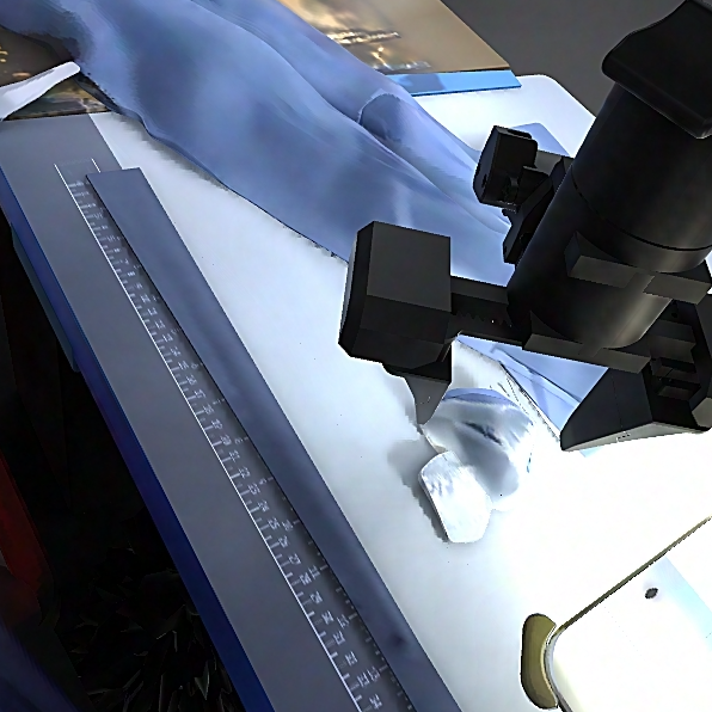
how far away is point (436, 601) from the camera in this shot 13.3 in
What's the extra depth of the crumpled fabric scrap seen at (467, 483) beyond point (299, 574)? 2.0 in
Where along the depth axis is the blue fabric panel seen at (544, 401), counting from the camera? 16.9 in
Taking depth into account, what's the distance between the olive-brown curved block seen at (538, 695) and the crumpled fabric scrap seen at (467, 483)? 4.1 in
